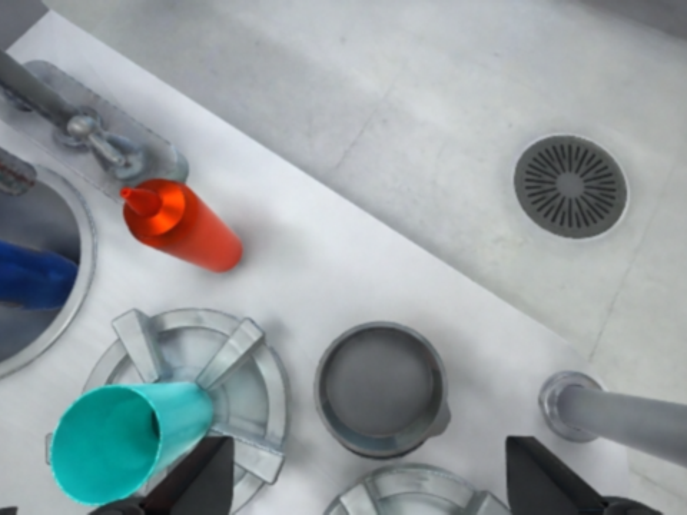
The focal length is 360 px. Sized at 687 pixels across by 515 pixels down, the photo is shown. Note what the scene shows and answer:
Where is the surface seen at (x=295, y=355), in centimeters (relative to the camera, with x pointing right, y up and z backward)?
(-3.2, -6.5, -24.4)

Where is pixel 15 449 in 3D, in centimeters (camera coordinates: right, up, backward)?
(-20.7, -12.2, -24.0)

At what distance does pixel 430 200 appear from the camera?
73.6 centimetres

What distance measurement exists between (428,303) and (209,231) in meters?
0.147

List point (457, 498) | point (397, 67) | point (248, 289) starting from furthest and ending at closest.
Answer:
point (397, 67) > point (248, 289) > point (457, 498)

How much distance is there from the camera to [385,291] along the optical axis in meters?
0.251

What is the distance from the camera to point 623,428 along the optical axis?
6.42 inches

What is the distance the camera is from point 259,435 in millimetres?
225

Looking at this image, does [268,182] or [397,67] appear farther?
[397,67]

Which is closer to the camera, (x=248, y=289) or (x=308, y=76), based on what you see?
(x=248, y=289)

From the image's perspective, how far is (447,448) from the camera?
0.739ft

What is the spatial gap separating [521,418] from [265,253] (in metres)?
0.203

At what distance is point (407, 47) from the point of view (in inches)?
32.48

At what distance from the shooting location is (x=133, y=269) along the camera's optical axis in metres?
0.265

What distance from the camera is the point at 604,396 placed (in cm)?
18.5

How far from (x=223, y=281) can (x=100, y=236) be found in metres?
0.098

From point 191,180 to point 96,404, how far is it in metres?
0.162
